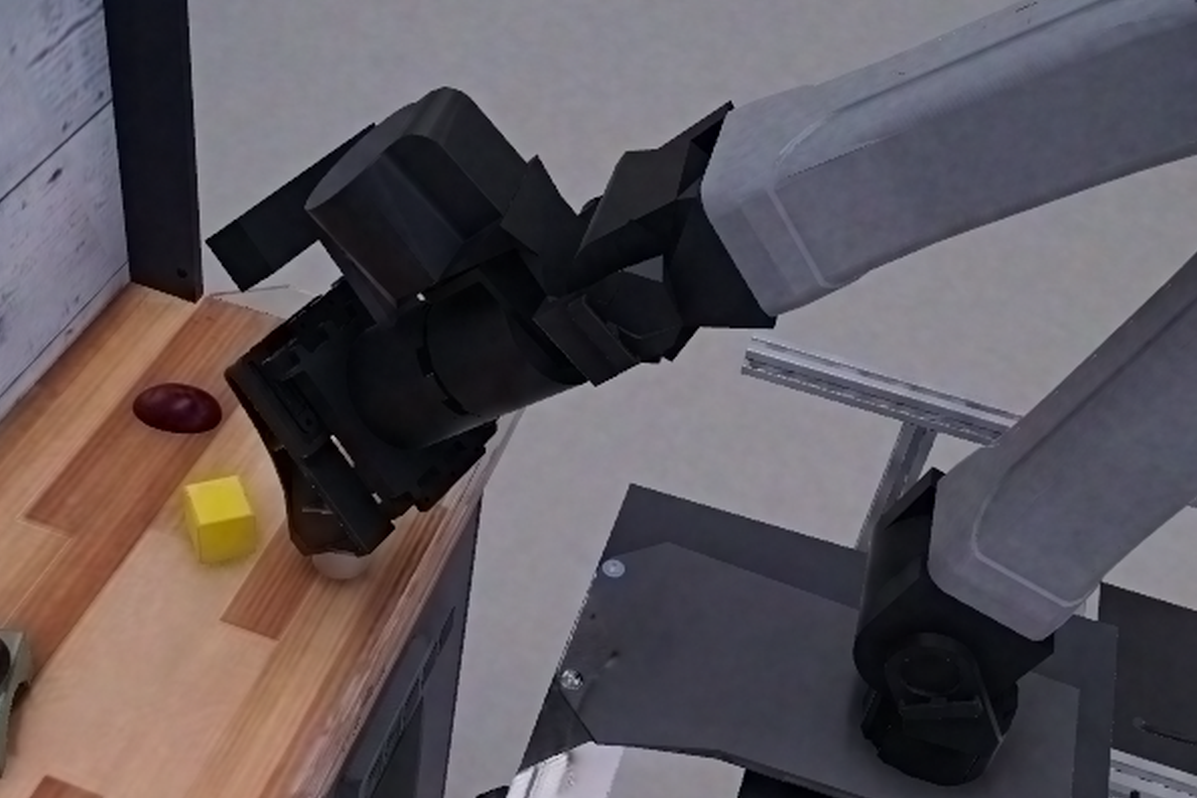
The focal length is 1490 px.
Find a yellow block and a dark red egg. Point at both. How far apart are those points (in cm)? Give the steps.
Yellow block: pixel (226, 518), depth ≈ 72.3 cm
Dark red egg: pixel (172, 397), depth ≈ 79.9 cm
Offset across the image ≈ 7.7 cm
Depth offset = 79.9 - 72.3 = 7.6 cm
Distance = sqrt(offset across the image^2 + depth offset^2) = sqrt(7.7^2 + 7.6^2) = 10.8 cm
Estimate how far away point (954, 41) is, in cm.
46.5
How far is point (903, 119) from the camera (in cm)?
45.9
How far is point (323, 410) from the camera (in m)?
0.625
